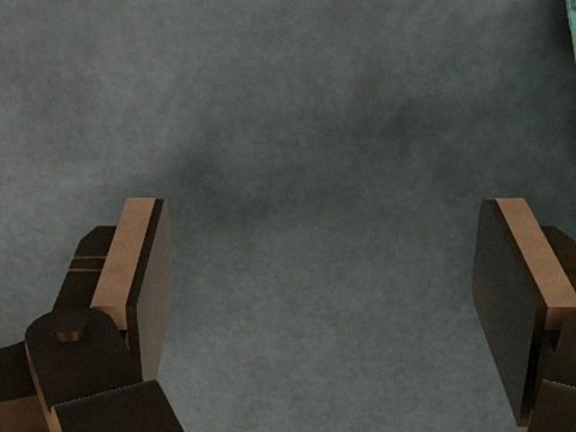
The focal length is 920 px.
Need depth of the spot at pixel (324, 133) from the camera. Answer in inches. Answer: About 7 in.
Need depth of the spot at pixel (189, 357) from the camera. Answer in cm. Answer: About 21 cm.
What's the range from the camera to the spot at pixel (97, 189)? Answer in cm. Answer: About 19 cm.
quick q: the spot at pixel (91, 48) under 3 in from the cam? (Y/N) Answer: N.
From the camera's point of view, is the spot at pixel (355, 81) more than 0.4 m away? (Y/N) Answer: N.
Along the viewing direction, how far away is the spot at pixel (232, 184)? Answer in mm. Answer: About 186 mm.
